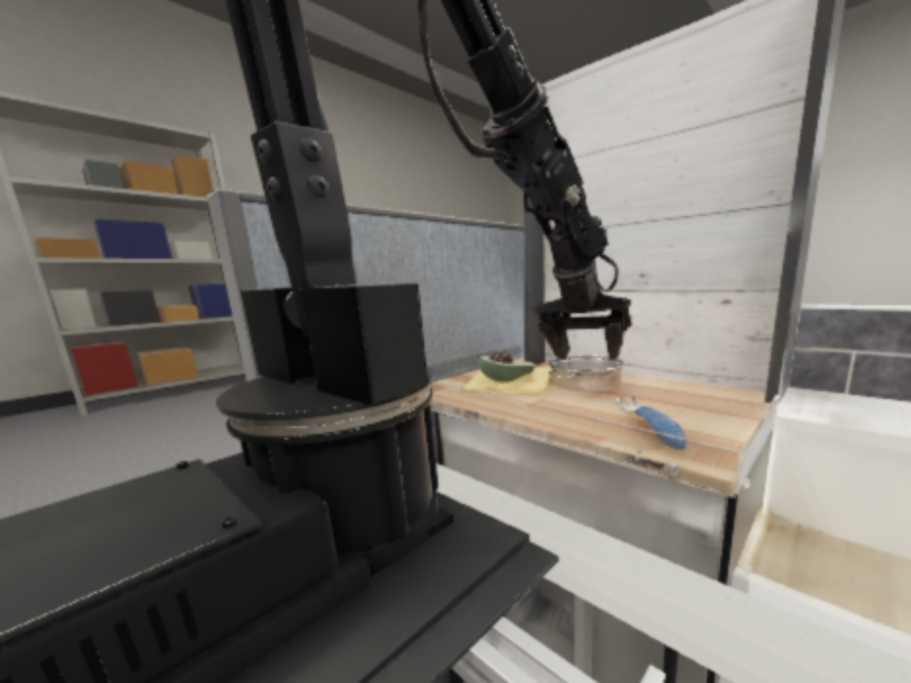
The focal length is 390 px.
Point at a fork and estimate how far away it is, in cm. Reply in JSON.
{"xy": [666, 425], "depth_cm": 33.1}
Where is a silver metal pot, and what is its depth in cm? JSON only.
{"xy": [604, 378], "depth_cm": 47.5}
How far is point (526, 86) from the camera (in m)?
0.263
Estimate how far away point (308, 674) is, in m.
0.137
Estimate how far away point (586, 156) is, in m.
0.541
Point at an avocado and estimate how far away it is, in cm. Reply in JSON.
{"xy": [497, 366], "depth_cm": 49.0}
